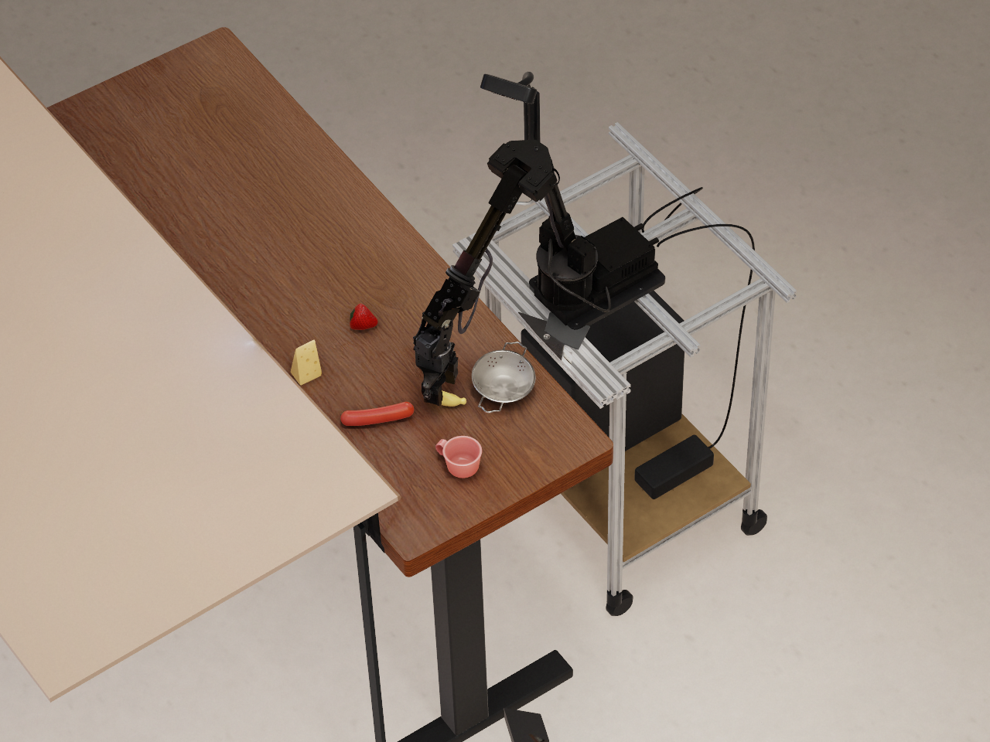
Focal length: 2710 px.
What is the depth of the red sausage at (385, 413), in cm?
426.9
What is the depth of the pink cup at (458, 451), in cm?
419.4
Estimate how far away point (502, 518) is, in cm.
418.2
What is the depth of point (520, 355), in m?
4.322
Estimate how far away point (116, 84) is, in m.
4.807
